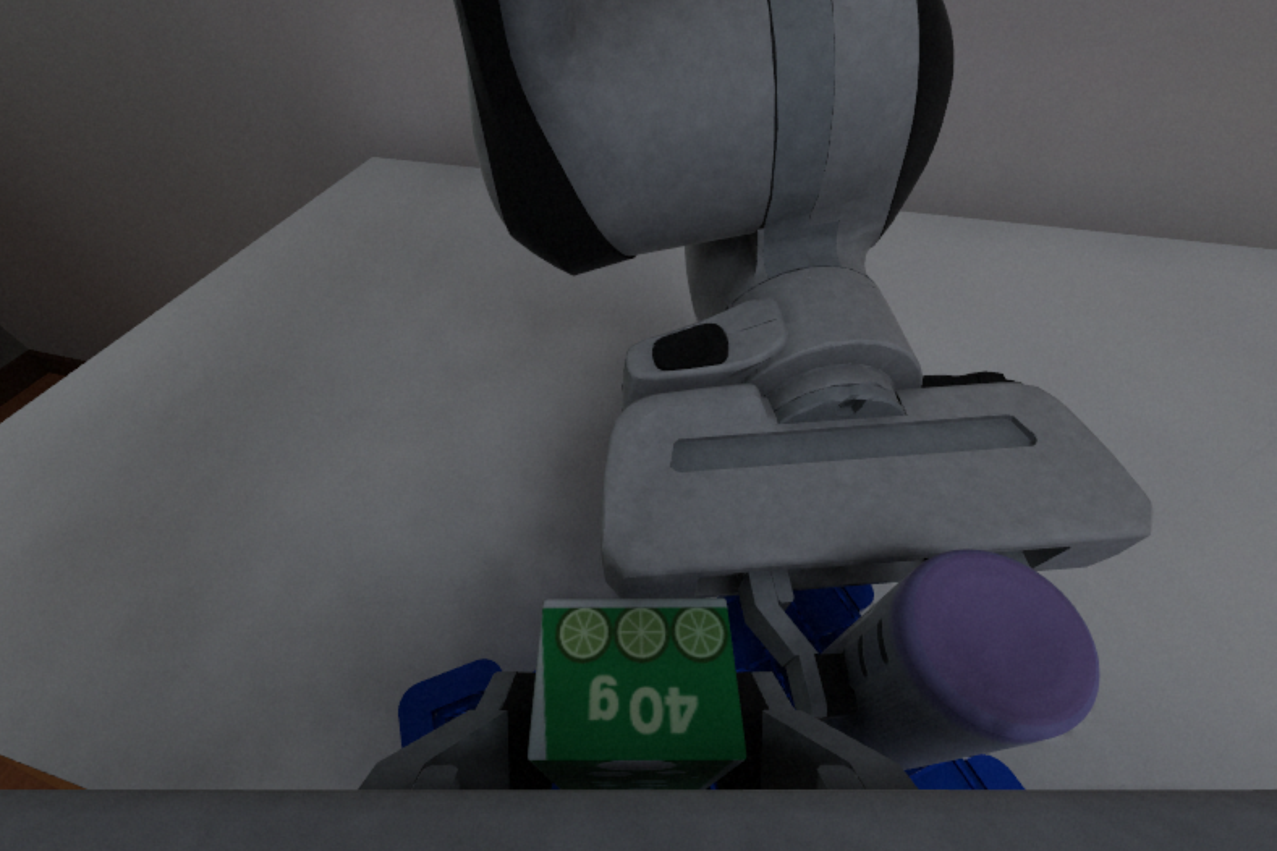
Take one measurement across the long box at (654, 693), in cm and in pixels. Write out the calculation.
Real size ~ 3.4 cm
Edge pixels: (534, 693), (737, 693)
Apparent size = 737 - 534 = 203 px
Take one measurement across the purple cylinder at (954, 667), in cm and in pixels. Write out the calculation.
Real size ~ 5.1 cm
Edge pixels: (932, 558), (973, 755)
Apparent size = sqrt((973 - 932)**2 + (755 - 558)**2) = 201 px
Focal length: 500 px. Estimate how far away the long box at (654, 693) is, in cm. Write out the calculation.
Distance from the camera = focal length * real size / apparent size = 500 * 3.4 / 203 = 8.4 cm
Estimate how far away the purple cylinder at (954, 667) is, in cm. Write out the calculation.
Distance from the camera = focal length * real size / apparent size = 500 * 5.1 / 201 = 12.7 cm
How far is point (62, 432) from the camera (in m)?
0.433
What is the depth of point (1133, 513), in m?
0.177
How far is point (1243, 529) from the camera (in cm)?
35.7
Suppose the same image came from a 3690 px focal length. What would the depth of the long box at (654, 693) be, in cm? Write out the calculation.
Distance from the camera = focal length * real size / apparent size = 3690 * 3.4 / 203 = 61.8 cm
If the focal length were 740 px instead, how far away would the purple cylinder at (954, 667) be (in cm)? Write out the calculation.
Distance from the camera = focal length * real size / apparent size = 740 * 5.1 / 201 = 18.8 cm
